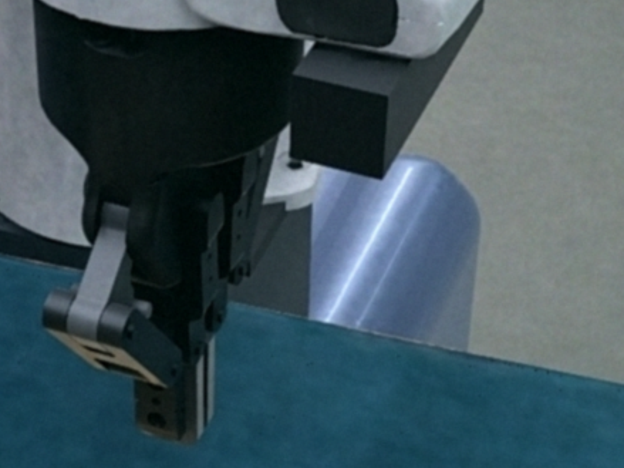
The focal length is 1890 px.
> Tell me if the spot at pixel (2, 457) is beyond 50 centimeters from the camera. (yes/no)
Yes.
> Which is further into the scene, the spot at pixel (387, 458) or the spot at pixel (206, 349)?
The spot at pixel (387, 458).
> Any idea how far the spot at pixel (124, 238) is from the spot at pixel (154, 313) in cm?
Around 7.7 centimeters.
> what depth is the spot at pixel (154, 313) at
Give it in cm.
Around 59.5 centimeters.
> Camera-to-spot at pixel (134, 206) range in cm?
Around 51.6 centimeters.
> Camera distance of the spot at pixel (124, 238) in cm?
Around 52.2 centimeters.
